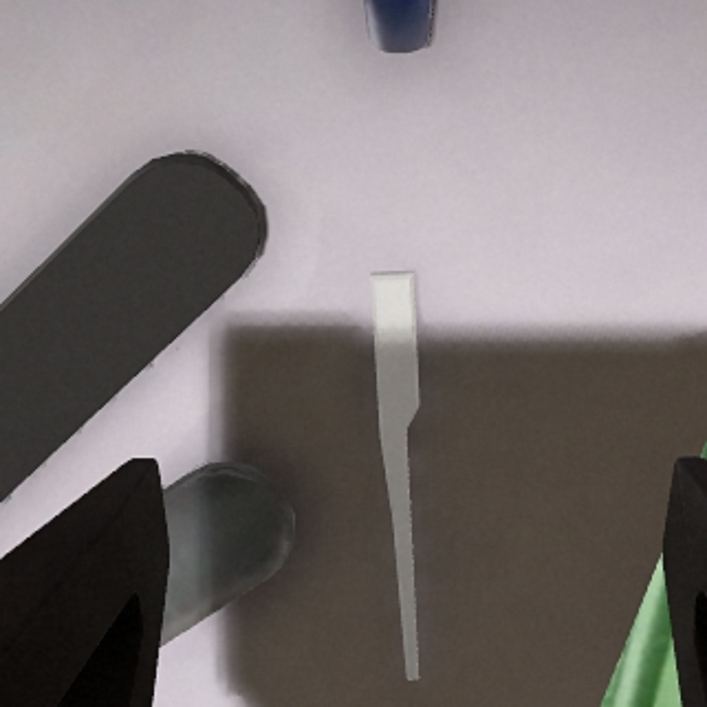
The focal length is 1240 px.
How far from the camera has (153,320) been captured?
0.588ft

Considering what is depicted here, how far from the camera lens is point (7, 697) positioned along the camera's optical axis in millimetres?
87

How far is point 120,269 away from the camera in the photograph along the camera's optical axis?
0.175 m

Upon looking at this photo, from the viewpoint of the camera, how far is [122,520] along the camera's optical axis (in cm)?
11.5

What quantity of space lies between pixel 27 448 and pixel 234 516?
0.106 ft

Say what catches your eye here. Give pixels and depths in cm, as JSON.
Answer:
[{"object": "long black sanding stick", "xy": [27, 371], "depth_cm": 18.1}]

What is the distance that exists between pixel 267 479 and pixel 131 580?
2.90 inches

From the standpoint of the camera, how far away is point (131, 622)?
12.3 cm

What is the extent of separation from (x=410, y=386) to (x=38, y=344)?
54mm

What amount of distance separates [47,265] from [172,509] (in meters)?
0.042

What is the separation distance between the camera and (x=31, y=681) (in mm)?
92

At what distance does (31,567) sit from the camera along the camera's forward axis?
0.101 metres

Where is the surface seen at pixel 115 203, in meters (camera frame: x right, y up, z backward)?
(-0.032, 0.020, -0.170)

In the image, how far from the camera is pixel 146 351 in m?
0.181

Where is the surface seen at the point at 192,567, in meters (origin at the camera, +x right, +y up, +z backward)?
(-0.025, -0.033, -0.194)
